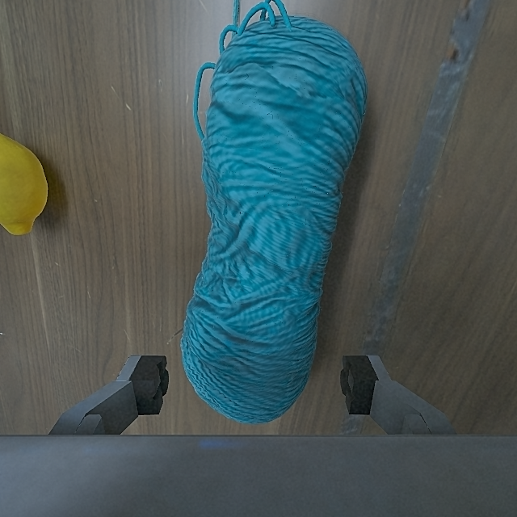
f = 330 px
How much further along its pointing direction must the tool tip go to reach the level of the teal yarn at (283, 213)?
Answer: 2.2 inches from the fingertips.
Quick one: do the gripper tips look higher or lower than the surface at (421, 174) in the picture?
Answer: In the picture, the gripper tips appear lower than the surface at (421, 174).
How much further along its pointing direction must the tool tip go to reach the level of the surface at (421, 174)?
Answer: 5.6 inches from the fingertips.
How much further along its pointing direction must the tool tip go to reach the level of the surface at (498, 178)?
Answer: 5.2 inches from the fingertips.
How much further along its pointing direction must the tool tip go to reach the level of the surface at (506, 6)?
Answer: 5.4 inches from the fingertips.
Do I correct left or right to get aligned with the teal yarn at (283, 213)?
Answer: Right.
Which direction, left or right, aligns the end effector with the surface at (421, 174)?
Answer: Looks like right.
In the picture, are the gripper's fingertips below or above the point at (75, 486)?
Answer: In the picture, the gripper's fingertips are above the point at (75, 486).
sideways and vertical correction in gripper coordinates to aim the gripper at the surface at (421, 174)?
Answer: Move 5.0 inches right and 2.4 inches up.
